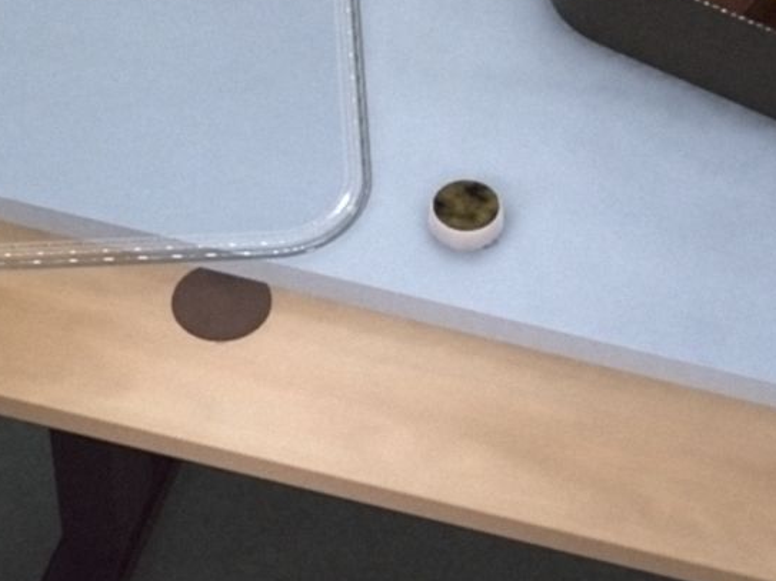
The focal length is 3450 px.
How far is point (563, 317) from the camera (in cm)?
166.7
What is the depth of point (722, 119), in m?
1.755
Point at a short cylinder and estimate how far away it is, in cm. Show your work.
Location: (466, 226)
Endpoints: (430, 214), (503, 214)
Apparent size = 503 − 430 = 73 px
Actual size ≈ 3.6 cm
Depth = focal length × actual size / apparent size = 3450 × 3.6 / 73 = 170.1 cm
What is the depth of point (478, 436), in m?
1.642
